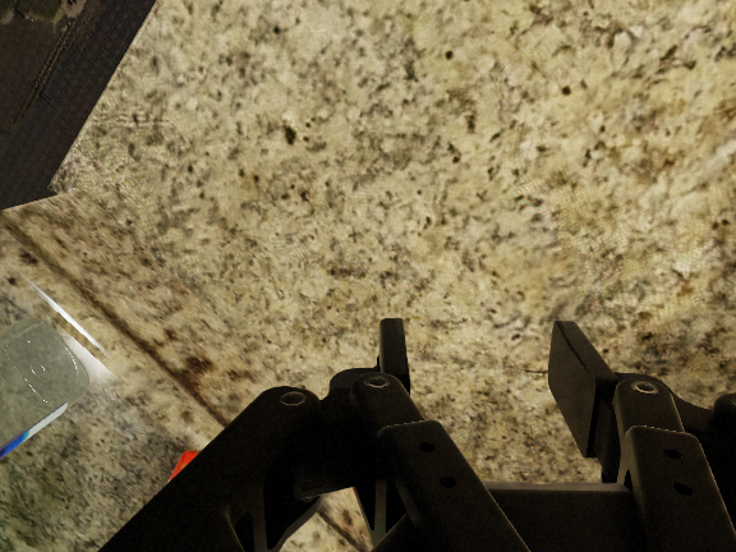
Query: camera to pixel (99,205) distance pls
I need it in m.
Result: ~0.456 m.
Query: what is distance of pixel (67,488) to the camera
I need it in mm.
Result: ~407 mm.
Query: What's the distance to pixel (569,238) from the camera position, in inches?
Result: ~14.5 in.
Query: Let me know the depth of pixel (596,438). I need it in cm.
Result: ~13.2 cm.
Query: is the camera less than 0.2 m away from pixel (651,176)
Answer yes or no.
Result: No.
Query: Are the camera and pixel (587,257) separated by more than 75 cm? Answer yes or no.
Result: No.
